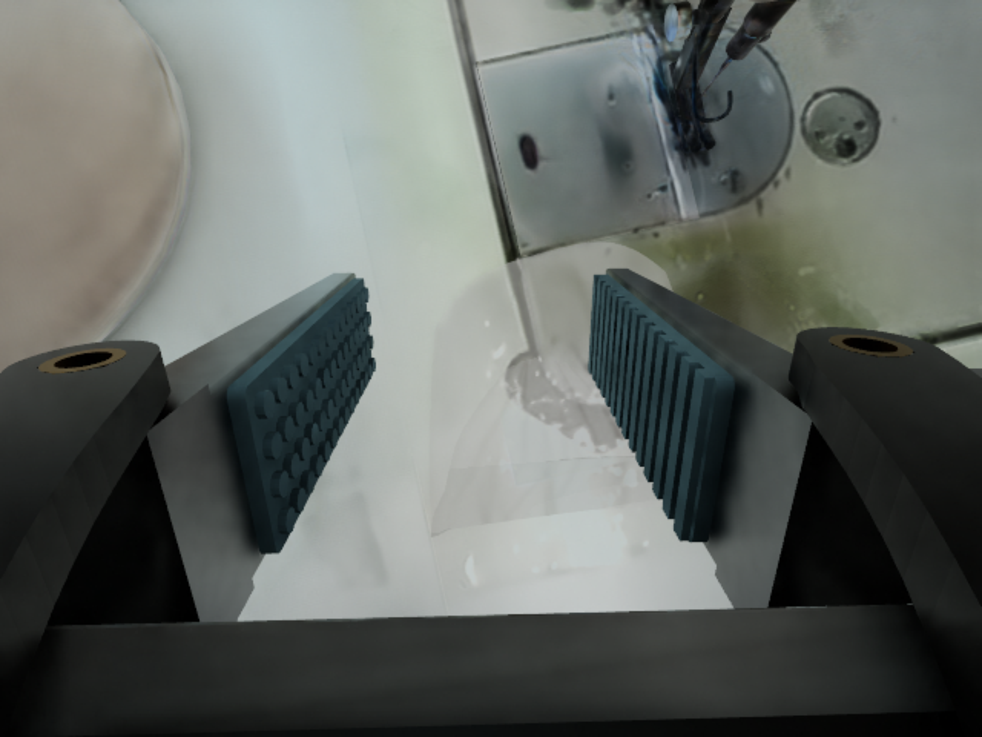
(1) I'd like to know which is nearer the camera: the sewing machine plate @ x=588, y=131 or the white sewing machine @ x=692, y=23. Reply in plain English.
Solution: In the comparison between the sewing machine plate @ x=588, y=131 and the white sewing machine @ x=692, y=23, the closer to the camera is the white sewing machine.
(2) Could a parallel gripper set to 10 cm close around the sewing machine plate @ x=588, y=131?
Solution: Yes.
